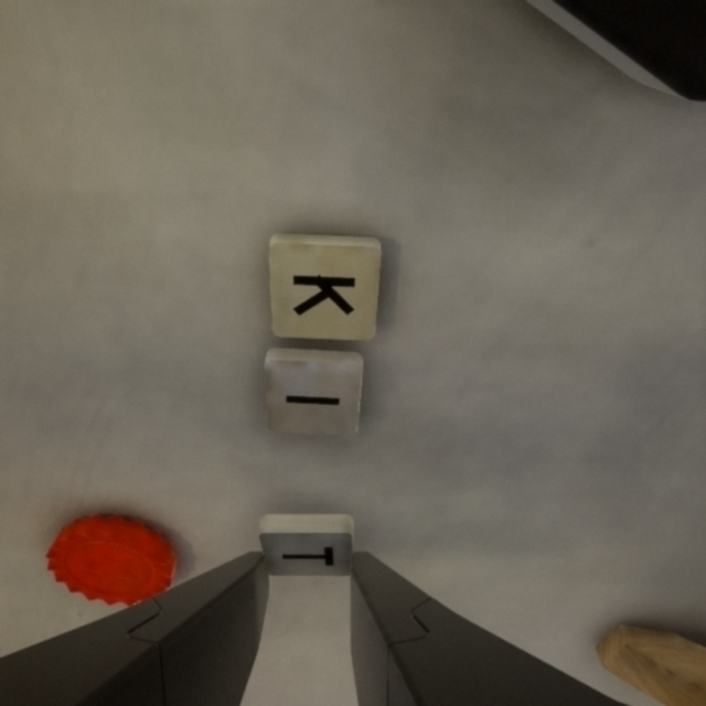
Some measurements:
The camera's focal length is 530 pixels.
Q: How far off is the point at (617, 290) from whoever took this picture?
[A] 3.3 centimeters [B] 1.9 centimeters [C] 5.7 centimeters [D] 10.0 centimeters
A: D
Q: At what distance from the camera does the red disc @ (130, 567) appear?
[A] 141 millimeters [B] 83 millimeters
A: A
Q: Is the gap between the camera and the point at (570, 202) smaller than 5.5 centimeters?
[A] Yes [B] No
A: B
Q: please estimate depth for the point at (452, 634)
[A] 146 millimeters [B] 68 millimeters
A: B
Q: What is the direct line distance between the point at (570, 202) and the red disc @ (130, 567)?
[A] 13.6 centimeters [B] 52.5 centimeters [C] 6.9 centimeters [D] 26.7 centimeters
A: A
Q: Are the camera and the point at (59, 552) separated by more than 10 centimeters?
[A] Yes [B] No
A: A
